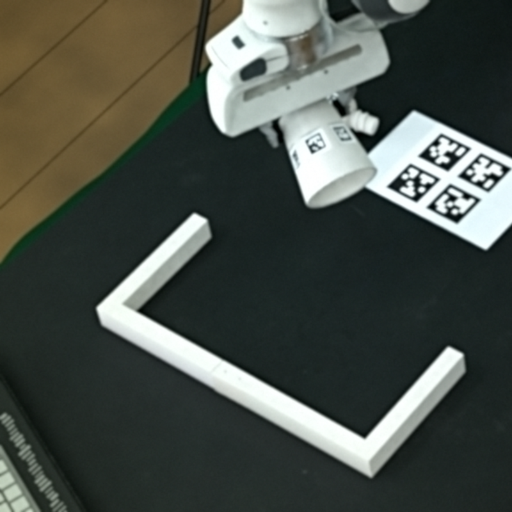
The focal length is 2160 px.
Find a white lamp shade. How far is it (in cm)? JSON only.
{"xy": [347, 171], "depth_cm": 232.7}
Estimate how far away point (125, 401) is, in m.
2.37
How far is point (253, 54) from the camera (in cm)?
225.5
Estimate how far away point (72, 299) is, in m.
2.48
